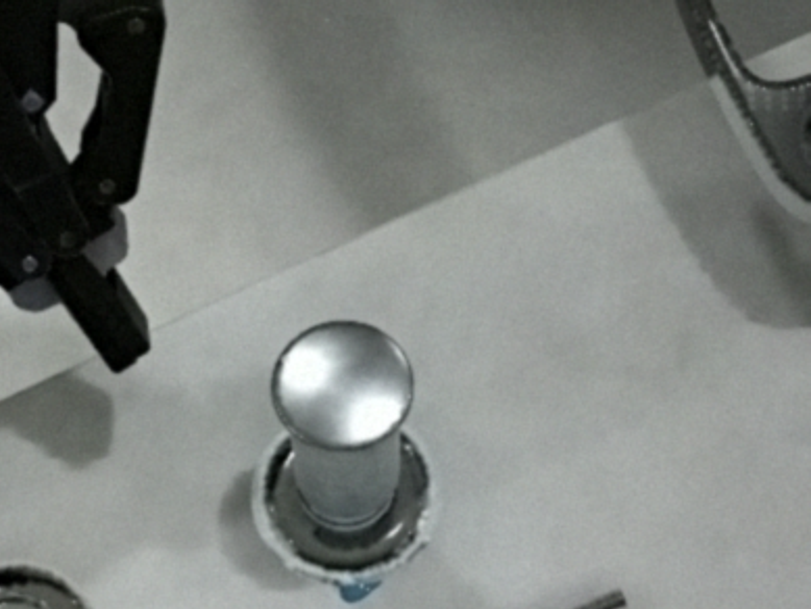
- What's the minimum gripper opening that fits around the grey soap dispenser at (332, 401)?
- about 0.03 metres
